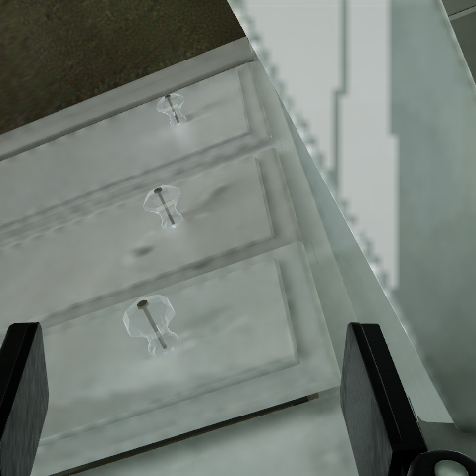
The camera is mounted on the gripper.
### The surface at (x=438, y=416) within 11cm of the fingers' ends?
no

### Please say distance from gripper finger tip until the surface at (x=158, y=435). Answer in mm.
262

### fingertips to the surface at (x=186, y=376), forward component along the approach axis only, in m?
0.212

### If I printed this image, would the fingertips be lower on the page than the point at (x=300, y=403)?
no

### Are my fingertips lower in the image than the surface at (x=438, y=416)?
no

